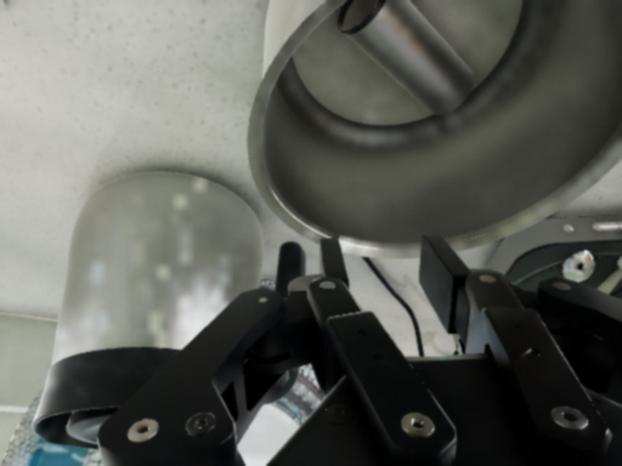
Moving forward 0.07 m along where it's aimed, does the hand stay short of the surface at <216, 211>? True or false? True
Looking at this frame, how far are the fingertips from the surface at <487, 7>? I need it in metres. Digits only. 0.167
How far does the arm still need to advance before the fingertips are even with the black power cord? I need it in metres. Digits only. 0.252
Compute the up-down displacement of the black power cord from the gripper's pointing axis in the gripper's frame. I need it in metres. down 0.128
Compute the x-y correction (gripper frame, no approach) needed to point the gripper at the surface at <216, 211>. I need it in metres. left 0.090, then down 0.030
